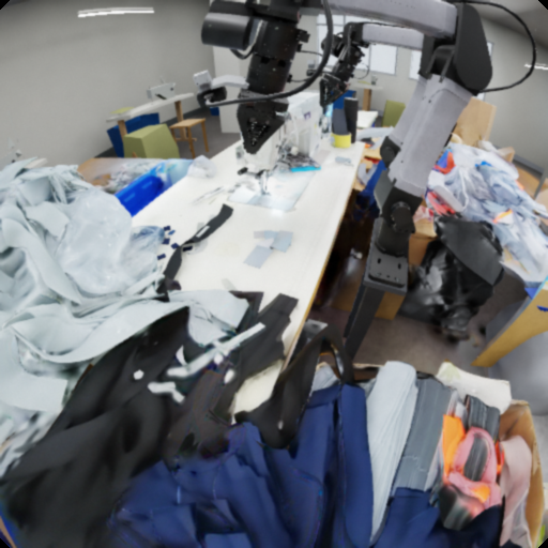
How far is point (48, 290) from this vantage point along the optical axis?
27.4 cm

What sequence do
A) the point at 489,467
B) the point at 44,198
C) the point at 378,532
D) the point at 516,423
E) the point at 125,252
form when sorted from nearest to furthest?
the point at 489,467, the point at 378,532, the point at 516,423, the point at 44,198, the point at 125,252

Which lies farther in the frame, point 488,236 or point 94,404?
point 488,236

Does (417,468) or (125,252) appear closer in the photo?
(417,468)

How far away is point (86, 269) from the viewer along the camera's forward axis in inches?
13.46

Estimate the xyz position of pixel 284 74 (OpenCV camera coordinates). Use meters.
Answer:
(0.014, -0.268, 0.281)

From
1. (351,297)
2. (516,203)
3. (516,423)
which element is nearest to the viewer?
(516,423)

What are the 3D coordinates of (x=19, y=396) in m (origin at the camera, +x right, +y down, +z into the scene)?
(-0.369, 0.178, 0.221)

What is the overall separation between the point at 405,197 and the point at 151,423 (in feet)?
1.57

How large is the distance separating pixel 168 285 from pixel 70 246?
20.6 cm

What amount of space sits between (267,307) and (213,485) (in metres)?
0.28

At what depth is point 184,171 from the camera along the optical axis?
1.30m

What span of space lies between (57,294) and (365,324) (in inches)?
26.15

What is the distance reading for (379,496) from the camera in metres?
0.20

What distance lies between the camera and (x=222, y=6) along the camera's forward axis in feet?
0.68

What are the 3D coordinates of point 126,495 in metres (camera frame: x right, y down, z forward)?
(-0.159, 0.239, 0.179)

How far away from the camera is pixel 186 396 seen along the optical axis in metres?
0.30

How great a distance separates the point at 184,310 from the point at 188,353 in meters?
0.06

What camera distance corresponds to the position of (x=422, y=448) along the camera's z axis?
0.22m

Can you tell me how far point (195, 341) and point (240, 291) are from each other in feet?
0.40

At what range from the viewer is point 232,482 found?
21.3 cm

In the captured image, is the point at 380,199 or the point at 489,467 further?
the point at 380,199

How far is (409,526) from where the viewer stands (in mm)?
147
